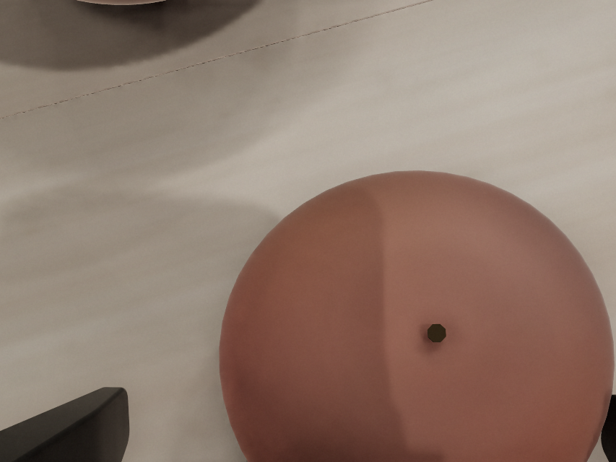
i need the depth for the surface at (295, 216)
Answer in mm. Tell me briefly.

The surface at (295, 216) sits about 103 millimetres away.

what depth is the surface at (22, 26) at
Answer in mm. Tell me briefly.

About 177 millimetres.

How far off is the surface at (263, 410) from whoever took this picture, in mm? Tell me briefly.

90 millimetres or so.

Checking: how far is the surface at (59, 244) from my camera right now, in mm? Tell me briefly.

Estimated at 158 millimetres.

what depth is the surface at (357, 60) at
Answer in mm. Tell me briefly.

About 173 millimetres from the camera.

